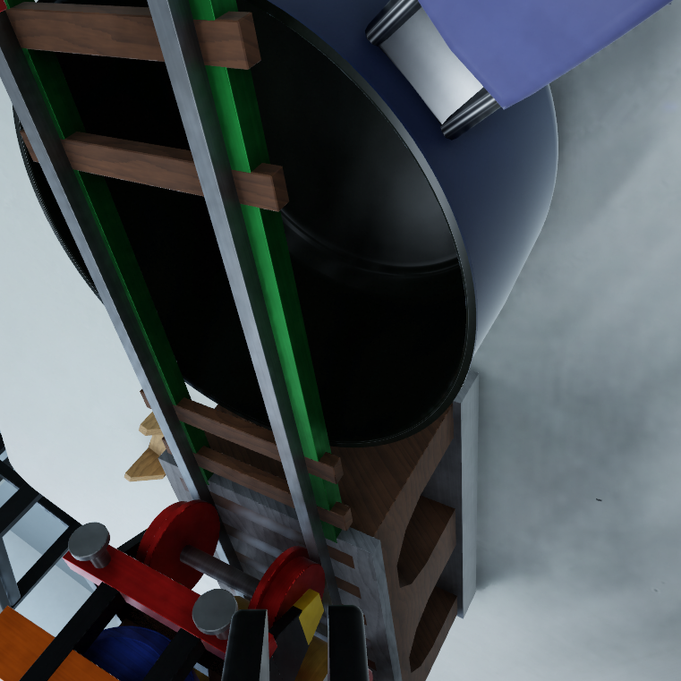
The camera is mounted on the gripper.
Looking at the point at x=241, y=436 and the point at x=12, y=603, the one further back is the point at x=12, y=603.
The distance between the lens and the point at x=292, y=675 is 10.7 in.
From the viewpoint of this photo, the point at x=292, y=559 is 10.9 in away.
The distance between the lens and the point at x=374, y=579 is 11.1 in.
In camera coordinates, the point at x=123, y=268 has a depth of 9.1 in.
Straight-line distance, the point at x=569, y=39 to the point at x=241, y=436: 7.1 in.
